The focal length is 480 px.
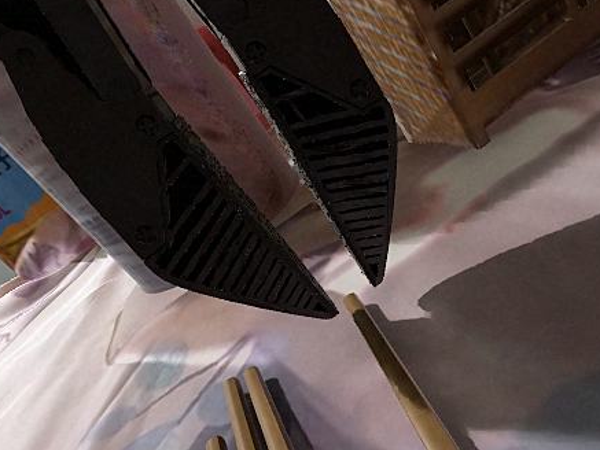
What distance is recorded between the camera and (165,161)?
11.8 centimetres

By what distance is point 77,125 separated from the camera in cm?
11.0

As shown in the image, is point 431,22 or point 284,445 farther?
point 431,22

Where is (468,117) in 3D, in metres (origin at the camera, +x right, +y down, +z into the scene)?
(0.071, -0.045, 0.198)

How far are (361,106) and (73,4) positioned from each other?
6.1cm

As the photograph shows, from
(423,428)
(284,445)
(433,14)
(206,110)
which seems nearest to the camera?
(423,428)

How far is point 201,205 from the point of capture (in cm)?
12.6

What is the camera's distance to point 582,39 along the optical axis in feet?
0.672

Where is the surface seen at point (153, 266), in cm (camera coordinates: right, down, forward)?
(-3.4, 1.0, 12.1)

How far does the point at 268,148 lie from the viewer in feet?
1.004

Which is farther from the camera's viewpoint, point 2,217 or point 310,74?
point 2,217

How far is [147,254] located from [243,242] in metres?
0.022

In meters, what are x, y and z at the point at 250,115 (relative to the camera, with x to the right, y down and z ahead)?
(-0.028, -0.065, 0.306)

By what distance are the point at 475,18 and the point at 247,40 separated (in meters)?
0.157

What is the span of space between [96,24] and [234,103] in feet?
0.624

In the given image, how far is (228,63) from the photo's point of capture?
17.13 inches

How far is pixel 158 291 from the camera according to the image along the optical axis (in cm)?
30.2

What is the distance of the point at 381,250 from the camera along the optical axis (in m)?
0.136

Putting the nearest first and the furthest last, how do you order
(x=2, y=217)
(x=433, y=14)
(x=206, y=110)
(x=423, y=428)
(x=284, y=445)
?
(x=423, y=428), (x=284, y=445), (x=433, y=14), (x=206, y=110), (x=2, y=217)

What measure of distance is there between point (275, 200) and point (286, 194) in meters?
0.011

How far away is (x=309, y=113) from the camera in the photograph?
12.3 centimetres

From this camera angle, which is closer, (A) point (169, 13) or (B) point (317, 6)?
(B) point (317, 6)

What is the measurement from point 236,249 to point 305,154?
0.029 meters
